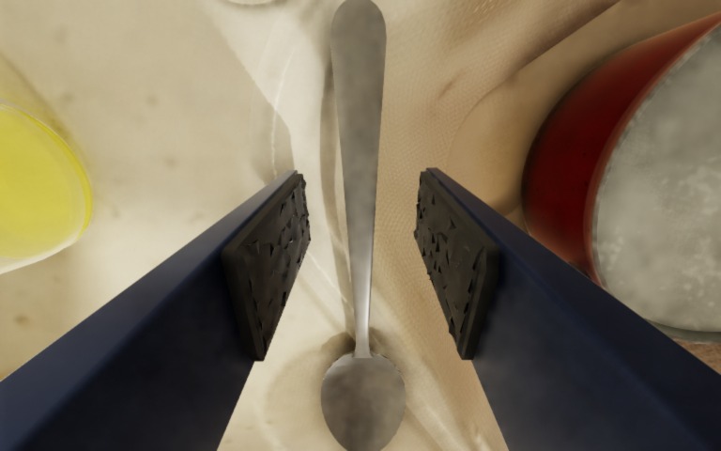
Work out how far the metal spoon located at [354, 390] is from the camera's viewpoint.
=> It's about 12.8 cm away.
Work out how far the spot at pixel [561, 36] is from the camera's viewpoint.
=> It's about 16.3 cm away.
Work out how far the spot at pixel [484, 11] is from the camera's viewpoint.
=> It's about 10.8 cm away.
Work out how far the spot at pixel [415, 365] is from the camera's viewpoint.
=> It's about 13.0 cm away.
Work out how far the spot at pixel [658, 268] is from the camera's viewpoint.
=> It's about 15.4 cm away.
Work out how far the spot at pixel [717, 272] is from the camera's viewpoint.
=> It's about 15.1 cm away.
